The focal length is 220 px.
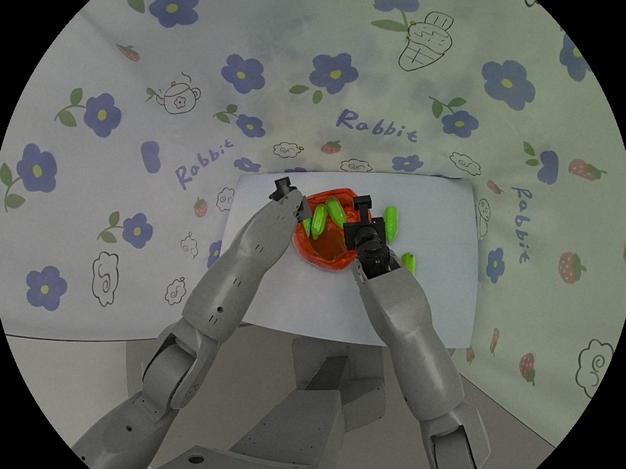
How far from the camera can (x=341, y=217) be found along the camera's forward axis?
2.408 ft

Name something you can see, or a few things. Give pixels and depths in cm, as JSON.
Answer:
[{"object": "green elongated vegetable", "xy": [337, 212], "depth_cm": 73.8}]

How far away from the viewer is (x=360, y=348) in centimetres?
107.1

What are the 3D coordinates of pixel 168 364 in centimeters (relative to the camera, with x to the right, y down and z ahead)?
(-23.3, 20.9, 26.4)

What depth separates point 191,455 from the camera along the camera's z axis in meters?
0.181

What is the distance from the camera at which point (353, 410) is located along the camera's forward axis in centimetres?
80.9

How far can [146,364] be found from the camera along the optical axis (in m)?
0.252

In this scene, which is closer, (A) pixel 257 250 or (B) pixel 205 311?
(B) pixel 205 311

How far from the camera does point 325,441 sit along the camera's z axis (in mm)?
314

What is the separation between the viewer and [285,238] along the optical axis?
42.1 centimetres

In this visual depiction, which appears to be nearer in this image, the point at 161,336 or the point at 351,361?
the point at 161,336

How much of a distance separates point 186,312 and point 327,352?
0.988 meters

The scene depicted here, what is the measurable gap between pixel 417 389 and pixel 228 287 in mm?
347

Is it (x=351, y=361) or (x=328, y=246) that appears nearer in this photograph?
(x=328, y=246)

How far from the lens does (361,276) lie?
1.318 feet

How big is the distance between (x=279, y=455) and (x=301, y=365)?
2.993ft

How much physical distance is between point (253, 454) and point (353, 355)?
0.904m

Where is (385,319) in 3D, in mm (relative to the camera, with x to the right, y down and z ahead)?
(117, 137, 331)
